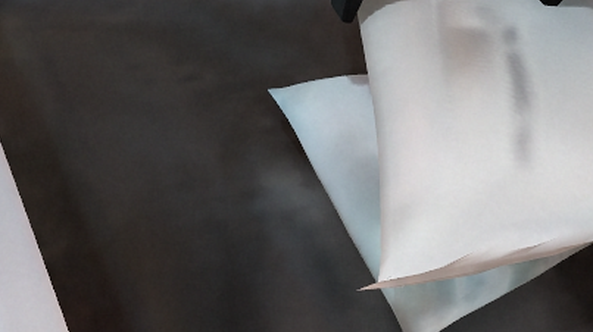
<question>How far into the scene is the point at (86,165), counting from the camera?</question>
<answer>477 mm</answer>
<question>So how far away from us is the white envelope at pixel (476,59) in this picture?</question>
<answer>420 mm</answer>
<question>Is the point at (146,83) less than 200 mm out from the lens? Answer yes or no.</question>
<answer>no</answer>
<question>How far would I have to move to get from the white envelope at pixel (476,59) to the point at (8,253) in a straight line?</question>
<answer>203 mm</answer>
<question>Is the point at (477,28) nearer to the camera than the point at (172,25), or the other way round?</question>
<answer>the point at (477,28)</answer>
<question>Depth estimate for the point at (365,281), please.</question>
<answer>446 mm</answer>
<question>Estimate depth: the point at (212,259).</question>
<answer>444 mm</answer>
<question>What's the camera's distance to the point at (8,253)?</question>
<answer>262 mm</answer>
